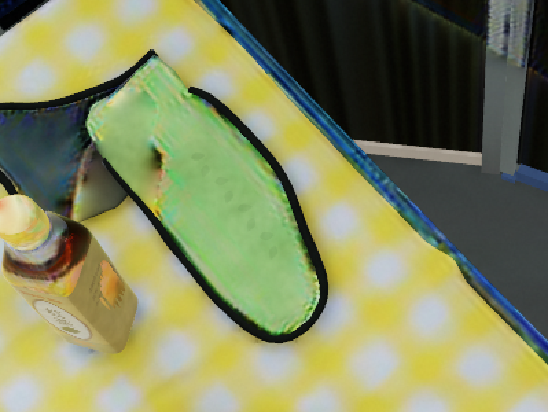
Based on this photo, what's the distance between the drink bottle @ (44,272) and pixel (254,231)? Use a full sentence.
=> The actual distance between the drink bottle @ (44,272) and pixel (254,231) is close to 19.7 cm.
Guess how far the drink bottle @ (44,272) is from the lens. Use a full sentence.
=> The drink bottle @ (44,272) is at a depth of 78.6 cm.
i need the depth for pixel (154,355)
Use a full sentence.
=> The camera is separated from pixel (154,355) by 92.3 cm.
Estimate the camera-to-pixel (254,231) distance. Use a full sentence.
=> In camera coordinates, pixel (254,231) has a depth of 93.2 cm.
